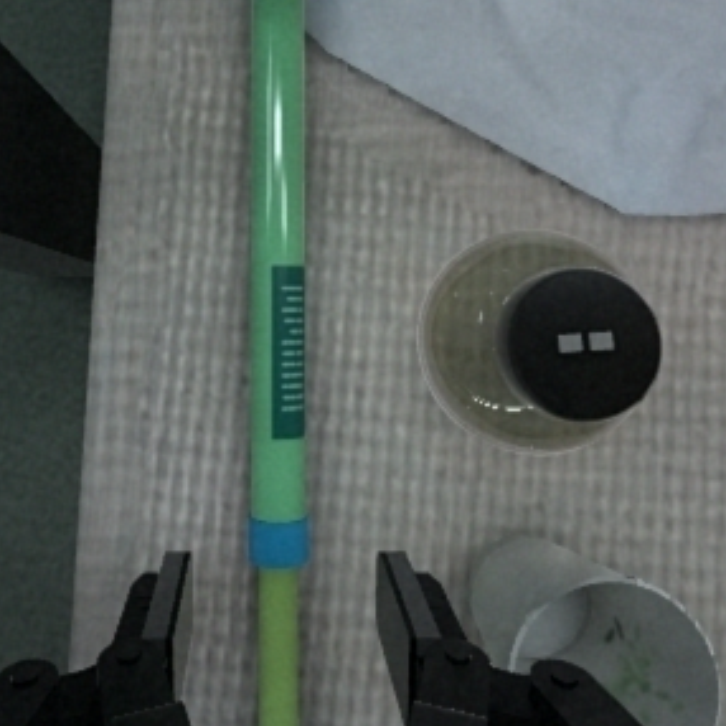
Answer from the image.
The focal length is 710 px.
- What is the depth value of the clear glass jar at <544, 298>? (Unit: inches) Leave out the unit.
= 10.5
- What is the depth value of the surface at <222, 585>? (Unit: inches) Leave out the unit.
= 13.3
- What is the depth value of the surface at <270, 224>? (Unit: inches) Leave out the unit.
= 11.9
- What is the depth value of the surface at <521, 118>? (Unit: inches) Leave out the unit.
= 13.3
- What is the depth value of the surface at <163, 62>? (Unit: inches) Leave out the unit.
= 12.5
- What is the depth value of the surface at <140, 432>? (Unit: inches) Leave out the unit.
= 12.8
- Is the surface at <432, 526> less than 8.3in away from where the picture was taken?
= no
